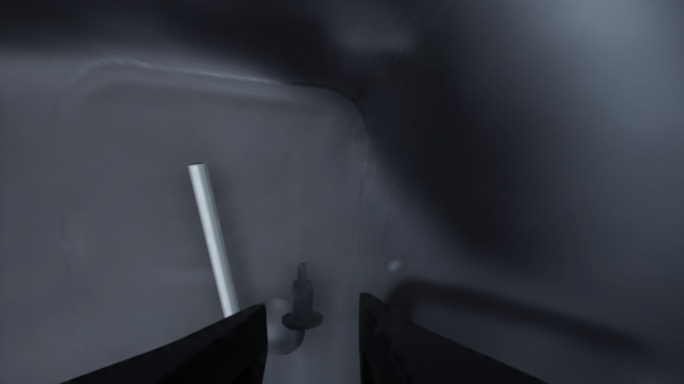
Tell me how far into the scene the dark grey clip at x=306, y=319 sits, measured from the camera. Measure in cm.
Around 9.0 centimetres.
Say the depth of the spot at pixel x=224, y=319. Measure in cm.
I'd say 6.7 centimetres.
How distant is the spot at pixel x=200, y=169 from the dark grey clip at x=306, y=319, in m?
About 0.049 metres apart.
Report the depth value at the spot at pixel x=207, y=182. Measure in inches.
Roughly 3.2 inches.
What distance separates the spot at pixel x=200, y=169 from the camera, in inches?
I'd say 3.1 inches.
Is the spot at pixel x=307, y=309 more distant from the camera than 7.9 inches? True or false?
false
